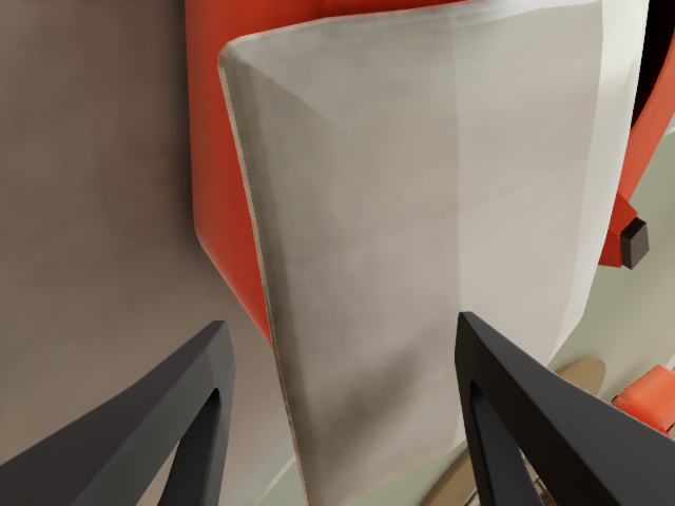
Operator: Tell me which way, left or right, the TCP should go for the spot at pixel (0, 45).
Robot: left
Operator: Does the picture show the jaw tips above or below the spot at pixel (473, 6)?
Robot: below
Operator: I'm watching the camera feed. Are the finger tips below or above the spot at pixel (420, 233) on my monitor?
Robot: below
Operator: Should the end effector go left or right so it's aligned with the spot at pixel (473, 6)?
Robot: right
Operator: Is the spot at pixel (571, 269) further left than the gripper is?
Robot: nope
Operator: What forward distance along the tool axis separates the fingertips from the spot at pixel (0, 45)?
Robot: 4.0 centimeters
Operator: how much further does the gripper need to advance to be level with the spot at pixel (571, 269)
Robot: 2.9 centimeters
